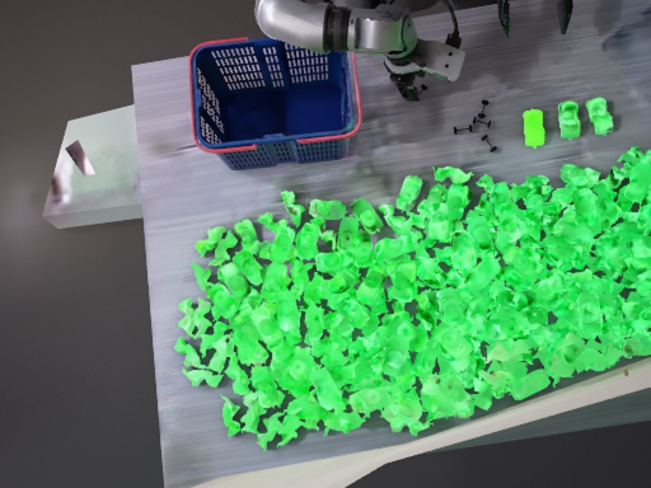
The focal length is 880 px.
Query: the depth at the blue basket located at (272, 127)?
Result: 1.45 m.
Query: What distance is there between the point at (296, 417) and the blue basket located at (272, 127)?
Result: 0.48 m.
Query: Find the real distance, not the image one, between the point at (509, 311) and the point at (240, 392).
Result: 0.41 m.
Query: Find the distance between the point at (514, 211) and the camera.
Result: 1.36 m.
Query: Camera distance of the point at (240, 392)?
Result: 1.29 m.
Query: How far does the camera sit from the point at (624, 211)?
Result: 1.33 m.
